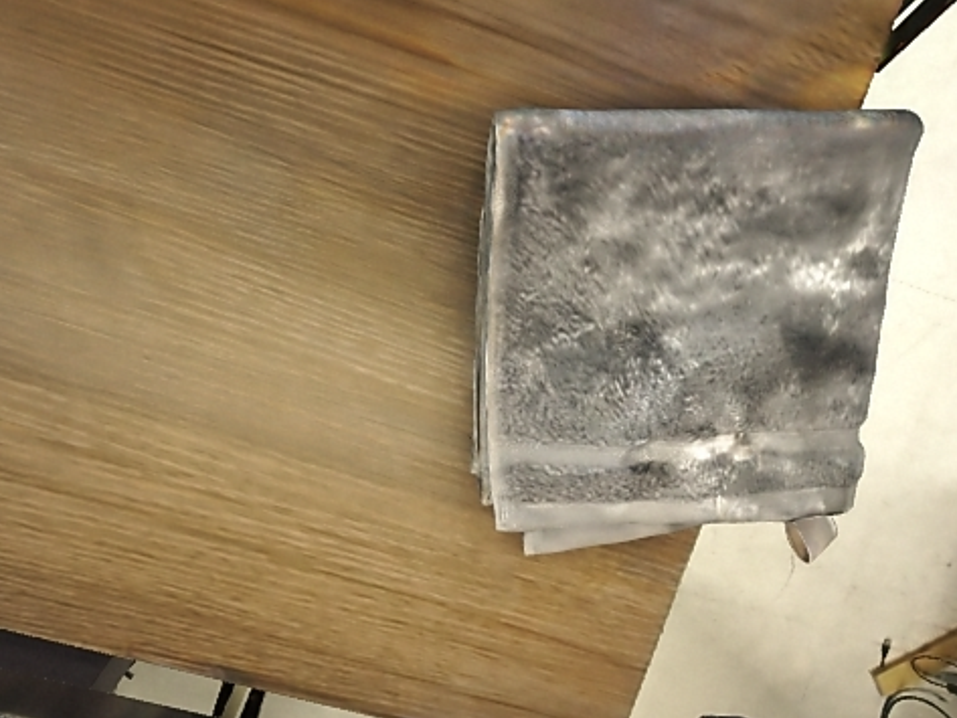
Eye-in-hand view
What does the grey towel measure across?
167 millimetres.
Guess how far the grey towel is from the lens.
217 millimetres.
